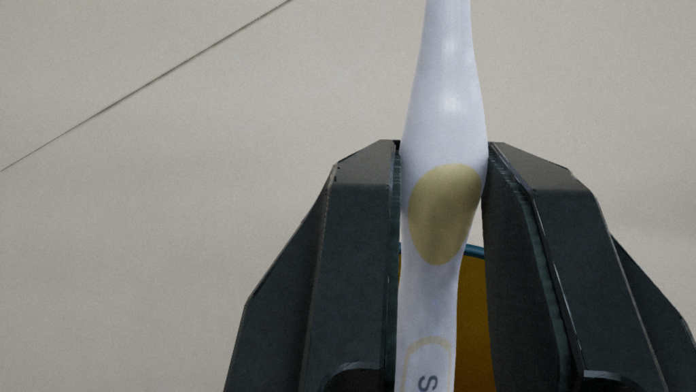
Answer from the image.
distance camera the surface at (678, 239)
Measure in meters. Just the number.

0.25

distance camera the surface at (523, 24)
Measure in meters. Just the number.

0.31

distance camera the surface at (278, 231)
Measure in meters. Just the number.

0.25

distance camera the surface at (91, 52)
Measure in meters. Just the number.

0.29

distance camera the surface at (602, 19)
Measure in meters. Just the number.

0.32

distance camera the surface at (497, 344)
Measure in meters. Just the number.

0.09

